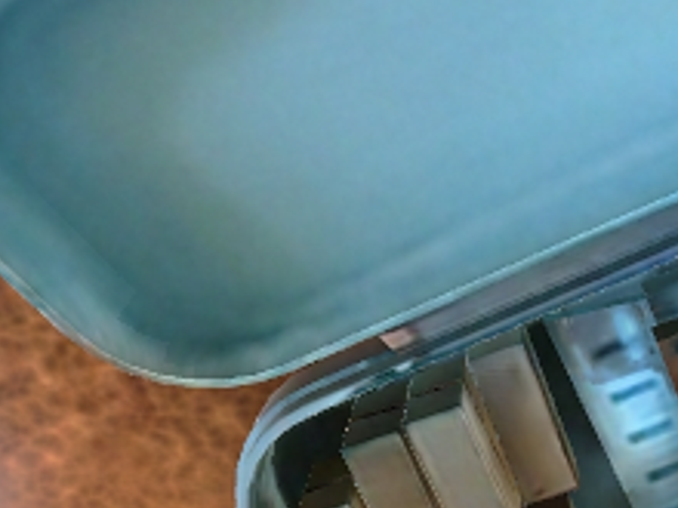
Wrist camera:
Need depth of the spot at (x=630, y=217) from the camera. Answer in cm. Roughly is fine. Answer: 14 centimetres
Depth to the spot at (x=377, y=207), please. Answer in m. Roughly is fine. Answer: 0.15 metres
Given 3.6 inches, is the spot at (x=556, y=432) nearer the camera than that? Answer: no
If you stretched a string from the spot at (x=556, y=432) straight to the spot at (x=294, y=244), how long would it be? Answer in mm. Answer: 60 millimetres
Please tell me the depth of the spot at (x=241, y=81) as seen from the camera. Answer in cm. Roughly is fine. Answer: 14 centimetres
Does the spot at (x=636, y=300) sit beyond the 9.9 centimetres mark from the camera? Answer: yes
